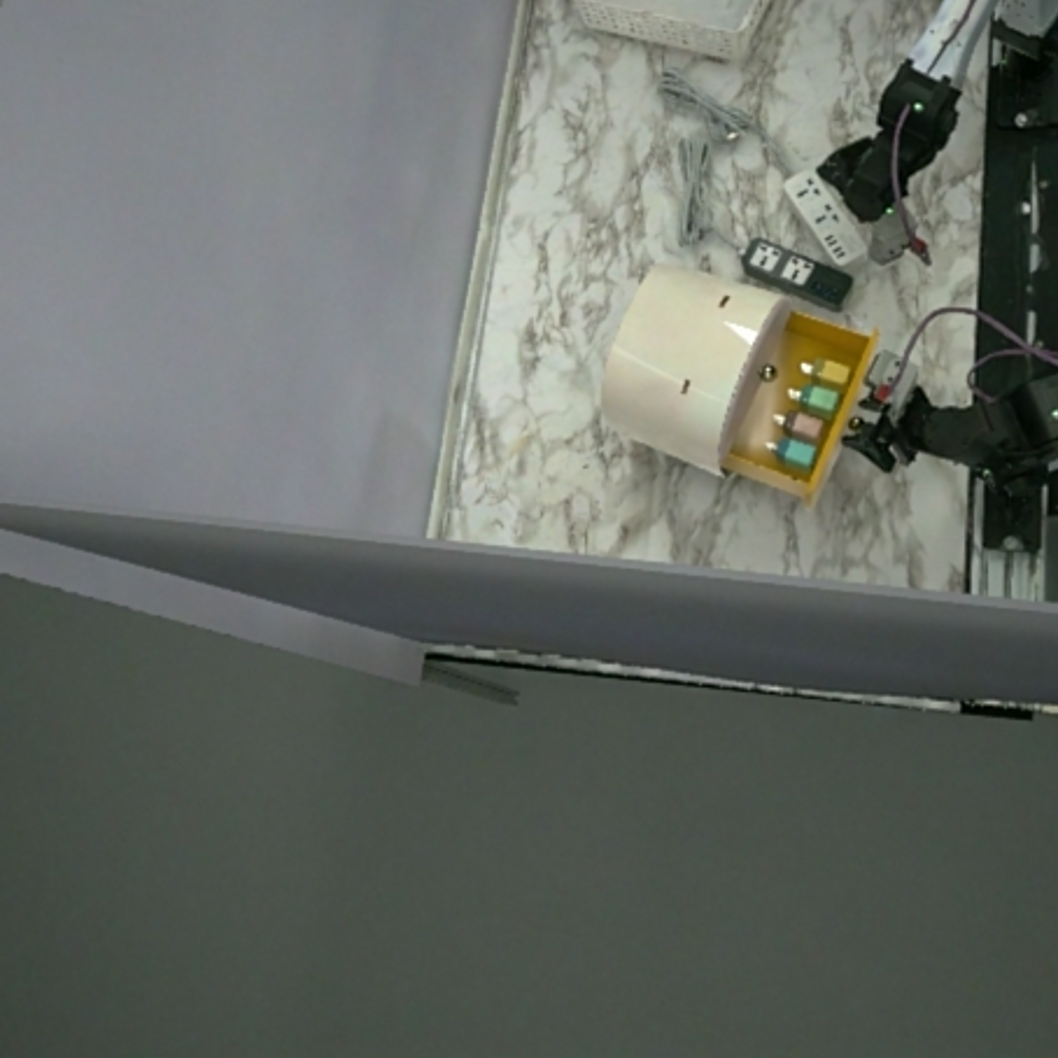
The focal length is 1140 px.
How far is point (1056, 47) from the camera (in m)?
1.506
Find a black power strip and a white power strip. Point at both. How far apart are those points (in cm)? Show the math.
Black power strip: at (809, 287), depth ~ 158.7 cm
White power strip: at (802, 196), depth ~ 162.9 cm
Difference across the image ~ 13.6 cm
Depth difference = 162.9 - 158.7 = 4.2 cm
Total distance = sqrt(difference across the image**2 + depth difference**2) = sqrt(13.6**2 + 4.2**2) = 14.2 cm
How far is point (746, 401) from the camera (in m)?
1.381
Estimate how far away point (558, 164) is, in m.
1.766
